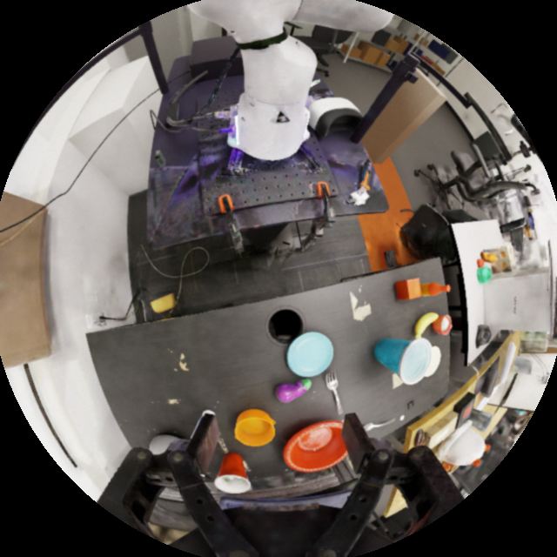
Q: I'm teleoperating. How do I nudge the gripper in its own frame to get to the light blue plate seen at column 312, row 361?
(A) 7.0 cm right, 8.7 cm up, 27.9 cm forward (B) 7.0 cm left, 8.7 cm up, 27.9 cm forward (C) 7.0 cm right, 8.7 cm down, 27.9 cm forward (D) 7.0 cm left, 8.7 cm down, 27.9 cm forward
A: C
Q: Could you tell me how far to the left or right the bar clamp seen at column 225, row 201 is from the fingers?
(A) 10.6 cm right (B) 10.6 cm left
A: B
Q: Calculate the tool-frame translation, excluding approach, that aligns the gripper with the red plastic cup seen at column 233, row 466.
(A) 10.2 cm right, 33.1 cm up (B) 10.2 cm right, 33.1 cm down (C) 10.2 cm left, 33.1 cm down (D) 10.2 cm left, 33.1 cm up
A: C
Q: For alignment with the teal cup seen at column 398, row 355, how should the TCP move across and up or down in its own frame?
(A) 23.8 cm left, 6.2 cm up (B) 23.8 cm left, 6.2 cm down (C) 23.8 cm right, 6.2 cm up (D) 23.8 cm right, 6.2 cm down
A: D
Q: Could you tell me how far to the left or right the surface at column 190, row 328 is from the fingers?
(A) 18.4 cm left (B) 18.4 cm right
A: A
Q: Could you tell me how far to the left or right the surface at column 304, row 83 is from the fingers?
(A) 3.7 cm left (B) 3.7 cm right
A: B
